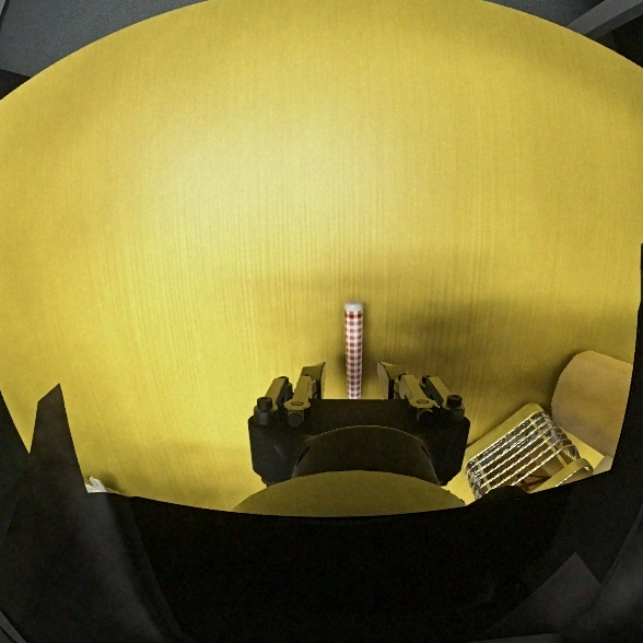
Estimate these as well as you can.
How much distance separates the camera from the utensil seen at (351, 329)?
roughly 0.240 m
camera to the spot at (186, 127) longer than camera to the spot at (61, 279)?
no
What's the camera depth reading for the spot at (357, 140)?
roughly 0.209 m
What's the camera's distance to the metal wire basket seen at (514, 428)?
roughly 0.252 m
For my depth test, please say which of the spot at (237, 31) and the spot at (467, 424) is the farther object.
the spot at (237, 31)
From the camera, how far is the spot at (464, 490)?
roughly 0.308 m
